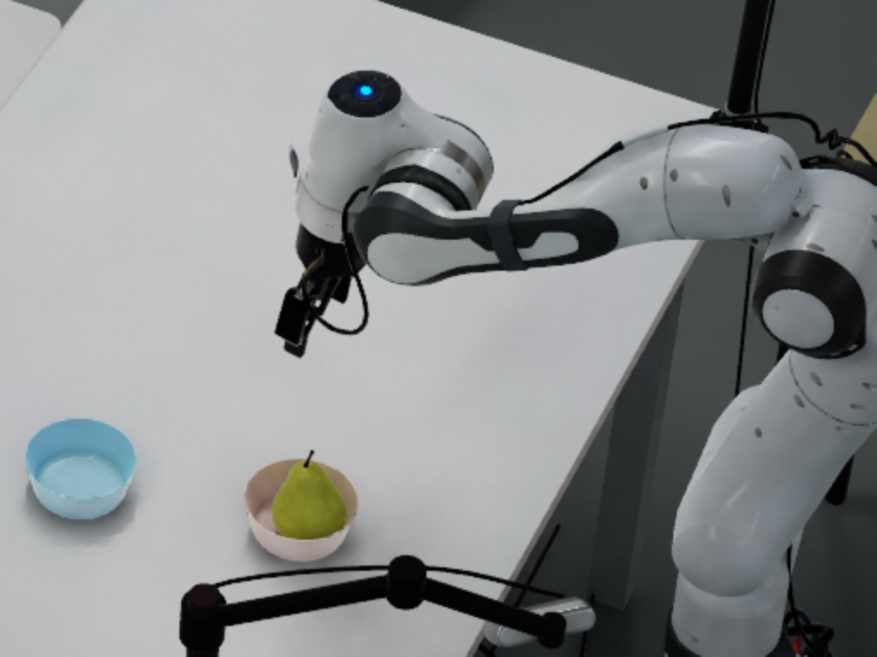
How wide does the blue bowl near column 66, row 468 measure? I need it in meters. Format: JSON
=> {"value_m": 0.12}
